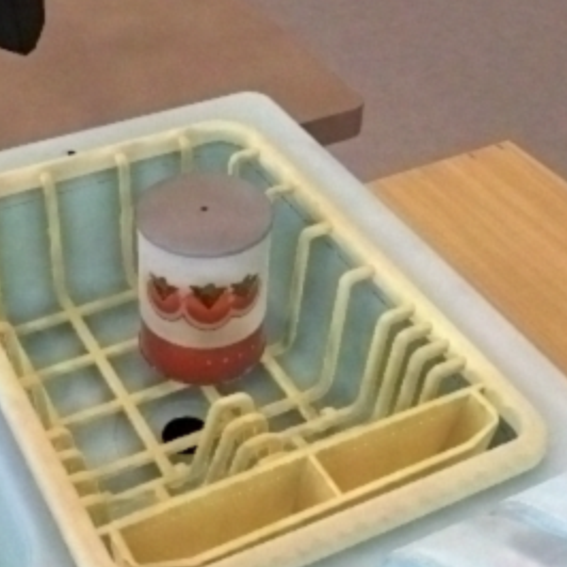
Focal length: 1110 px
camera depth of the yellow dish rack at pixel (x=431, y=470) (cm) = 30.1
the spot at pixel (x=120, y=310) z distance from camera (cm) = 42.5
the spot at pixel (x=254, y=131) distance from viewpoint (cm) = 41.6
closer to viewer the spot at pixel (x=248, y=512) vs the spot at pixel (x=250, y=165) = spot at pixel (x=248, y=512)
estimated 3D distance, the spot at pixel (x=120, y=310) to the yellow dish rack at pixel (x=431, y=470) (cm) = 16.5
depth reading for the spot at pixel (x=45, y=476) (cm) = 28.6
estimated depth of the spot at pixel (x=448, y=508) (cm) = 29.7
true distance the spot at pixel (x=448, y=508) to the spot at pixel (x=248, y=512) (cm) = 5.3
